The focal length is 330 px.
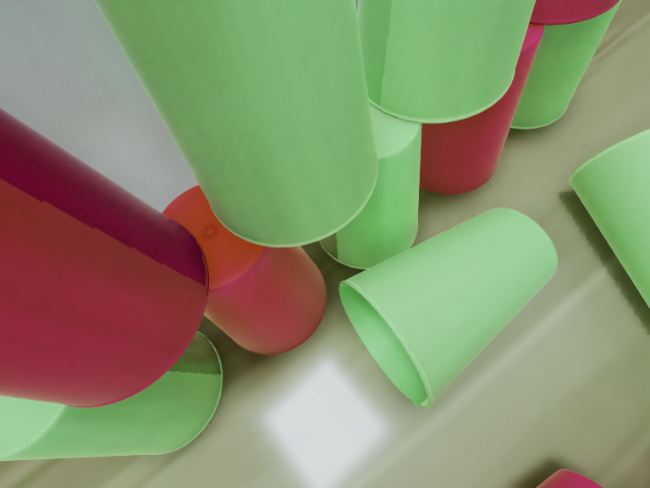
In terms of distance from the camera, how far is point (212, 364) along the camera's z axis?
0.167 meters

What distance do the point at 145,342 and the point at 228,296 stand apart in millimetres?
31

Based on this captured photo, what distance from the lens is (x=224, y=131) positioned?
0.066 metres

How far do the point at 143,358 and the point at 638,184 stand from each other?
197 mm

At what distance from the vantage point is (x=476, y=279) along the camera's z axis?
12.8 cm

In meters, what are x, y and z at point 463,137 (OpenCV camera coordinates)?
(0.068, -0.052, 0.164)

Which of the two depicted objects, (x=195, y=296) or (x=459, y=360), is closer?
(x=195, y=296)

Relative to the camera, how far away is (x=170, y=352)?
3.55 inches

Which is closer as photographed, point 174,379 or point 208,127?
point 208,127

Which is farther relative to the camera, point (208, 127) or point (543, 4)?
point (543, 4)

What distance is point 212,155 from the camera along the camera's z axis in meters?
0.073

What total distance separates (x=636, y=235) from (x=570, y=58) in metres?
0.097

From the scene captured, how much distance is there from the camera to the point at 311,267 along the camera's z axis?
0.161m

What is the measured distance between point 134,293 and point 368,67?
101 mm

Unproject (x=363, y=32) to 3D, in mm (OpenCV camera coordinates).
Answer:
(13, -69, 110)

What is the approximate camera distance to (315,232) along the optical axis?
0.329 feet

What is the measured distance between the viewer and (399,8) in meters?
0.093

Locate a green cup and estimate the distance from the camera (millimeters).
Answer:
[448, 308], 121 millimeters
